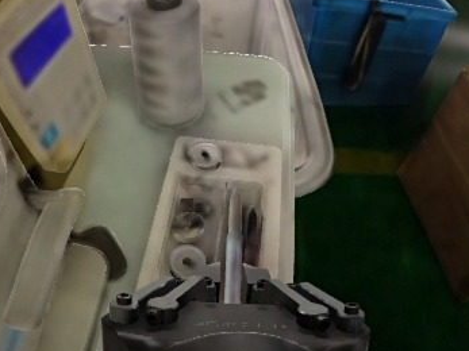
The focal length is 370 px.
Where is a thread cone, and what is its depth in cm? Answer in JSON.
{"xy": [173, 96], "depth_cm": 29.3}
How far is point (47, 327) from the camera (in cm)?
19.3
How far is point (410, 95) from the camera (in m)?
1.442
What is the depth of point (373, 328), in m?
0.842
